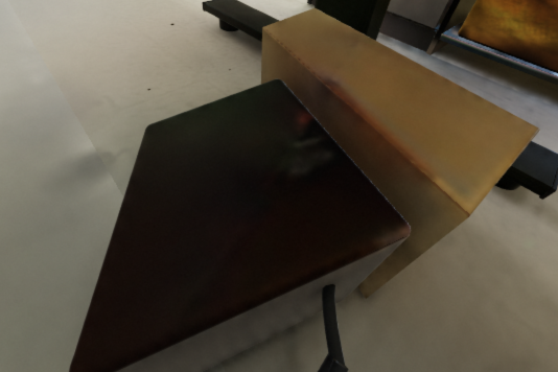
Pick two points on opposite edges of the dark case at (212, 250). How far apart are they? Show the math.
Real span ≈ 14.1 cm
Edge pixels: (149, 125), (259, 342)
Span in the image = √((259 − 149)² + (342 − 125)²) = 243 px
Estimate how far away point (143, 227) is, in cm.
10.7
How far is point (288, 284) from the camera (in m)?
0.10
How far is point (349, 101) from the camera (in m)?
0.15
